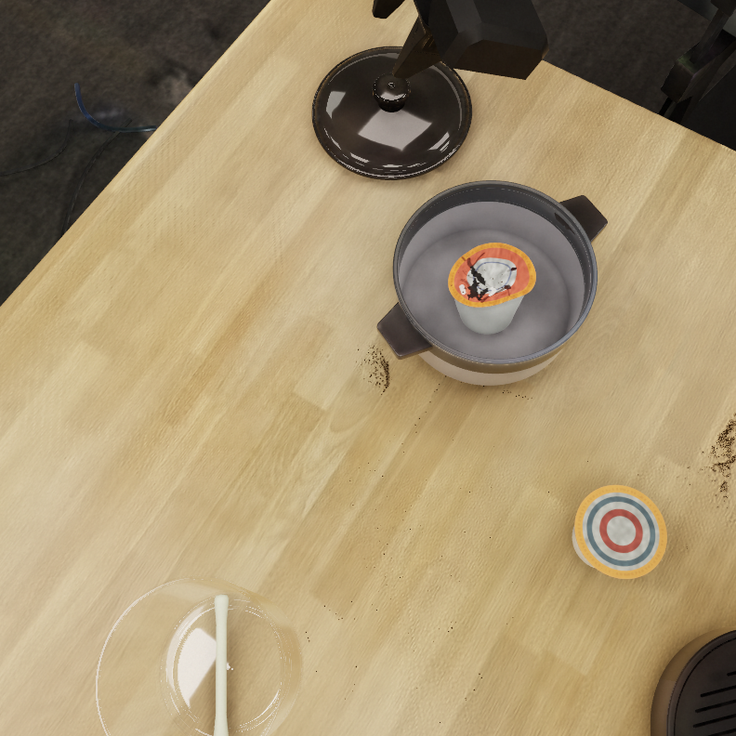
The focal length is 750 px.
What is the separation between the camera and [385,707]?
17.20 inches

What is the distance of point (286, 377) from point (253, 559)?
0.118 metres

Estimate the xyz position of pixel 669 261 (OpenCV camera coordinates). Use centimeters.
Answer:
(20.9, -7.4, 51.9)

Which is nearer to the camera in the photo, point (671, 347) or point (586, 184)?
point (671, 347)

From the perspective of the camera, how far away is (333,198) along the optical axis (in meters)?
0.546

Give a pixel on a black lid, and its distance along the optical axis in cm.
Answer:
(349, 113), 55.1 cm

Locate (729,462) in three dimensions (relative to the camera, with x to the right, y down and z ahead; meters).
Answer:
(0.226, 0.059, 0.473)

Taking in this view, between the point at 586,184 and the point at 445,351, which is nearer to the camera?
the point at 445,351

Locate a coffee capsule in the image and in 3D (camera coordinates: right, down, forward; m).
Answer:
(490,269), at (0.076, -0.061, 0.469)

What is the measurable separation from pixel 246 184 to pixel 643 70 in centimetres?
115.1

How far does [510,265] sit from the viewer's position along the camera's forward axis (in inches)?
18.47

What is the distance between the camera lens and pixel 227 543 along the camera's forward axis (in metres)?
0.470

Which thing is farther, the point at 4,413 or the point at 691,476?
the point at 4,413

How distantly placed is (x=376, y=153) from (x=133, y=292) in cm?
19.9

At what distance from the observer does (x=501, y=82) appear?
57.4 cm

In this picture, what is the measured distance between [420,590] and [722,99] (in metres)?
1.032

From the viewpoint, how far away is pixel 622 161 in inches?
21.52

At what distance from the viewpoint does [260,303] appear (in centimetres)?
52.1

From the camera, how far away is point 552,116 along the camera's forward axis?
22.11 inches
